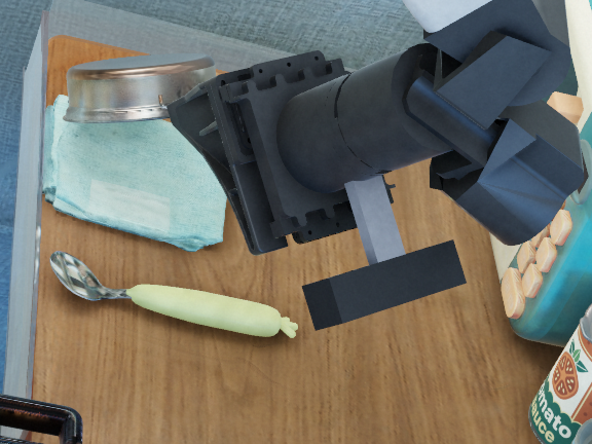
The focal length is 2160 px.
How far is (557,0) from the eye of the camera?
1077 millimetres

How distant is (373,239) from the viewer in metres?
1.155

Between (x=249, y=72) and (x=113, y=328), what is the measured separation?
0.167 m

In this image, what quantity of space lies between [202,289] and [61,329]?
101 mm

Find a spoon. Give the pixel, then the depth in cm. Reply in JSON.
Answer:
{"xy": [244, 322], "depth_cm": 124.7}

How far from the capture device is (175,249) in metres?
1.294

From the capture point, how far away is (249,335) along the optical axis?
125.9 centimetres

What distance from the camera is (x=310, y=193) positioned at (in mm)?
1176

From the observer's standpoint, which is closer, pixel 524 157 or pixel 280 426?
pixel 524 157

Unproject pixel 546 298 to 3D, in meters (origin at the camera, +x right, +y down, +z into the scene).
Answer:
(0.149, 0.046, 1.286)

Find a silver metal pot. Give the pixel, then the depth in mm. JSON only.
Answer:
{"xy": [117, 81], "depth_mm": 1261}

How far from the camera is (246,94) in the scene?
1.164 m

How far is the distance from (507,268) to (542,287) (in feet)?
0.210

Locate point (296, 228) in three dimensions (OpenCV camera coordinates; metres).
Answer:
(0.000, 0.004, 1.173)

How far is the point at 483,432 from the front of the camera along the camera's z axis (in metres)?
1.263

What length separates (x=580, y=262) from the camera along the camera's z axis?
1264 mm

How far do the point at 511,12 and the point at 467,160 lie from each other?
0.101 meters

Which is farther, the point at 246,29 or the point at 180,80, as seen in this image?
the point at 246,29
